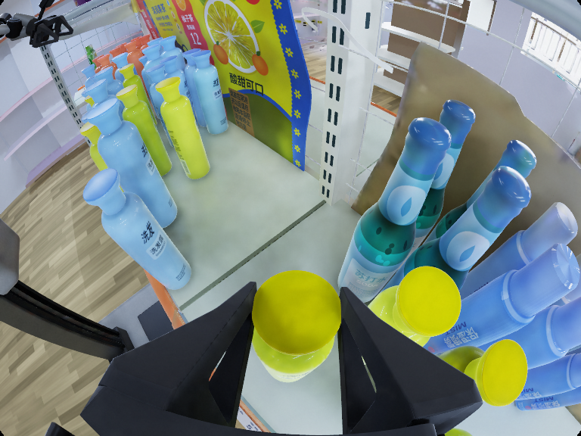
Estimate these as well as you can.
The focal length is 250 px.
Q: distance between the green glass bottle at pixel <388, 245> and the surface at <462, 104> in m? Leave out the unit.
0.128
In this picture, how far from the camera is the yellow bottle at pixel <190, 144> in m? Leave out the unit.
0.376
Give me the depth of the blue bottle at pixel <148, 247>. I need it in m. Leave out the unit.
0.227
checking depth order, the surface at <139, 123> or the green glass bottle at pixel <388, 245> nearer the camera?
green glass bottle at pixel <388, 245>
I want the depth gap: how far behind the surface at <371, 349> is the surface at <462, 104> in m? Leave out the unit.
0.083
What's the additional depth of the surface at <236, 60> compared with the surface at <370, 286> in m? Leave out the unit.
0.135
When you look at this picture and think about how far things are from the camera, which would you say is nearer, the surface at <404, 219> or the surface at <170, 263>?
surface at <404, 219>
